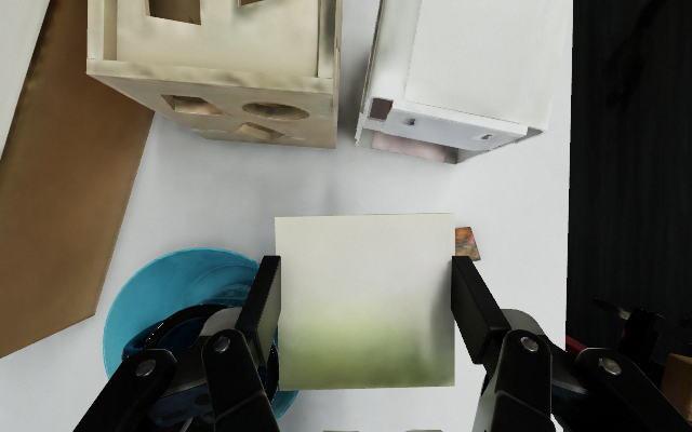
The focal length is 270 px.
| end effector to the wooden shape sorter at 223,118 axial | 12.6 centimeters |
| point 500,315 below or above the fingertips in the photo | below |
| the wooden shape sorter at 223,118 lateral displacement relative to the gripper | 10.7 centimeters left |
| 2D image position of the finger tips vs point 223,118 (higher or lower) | lower |
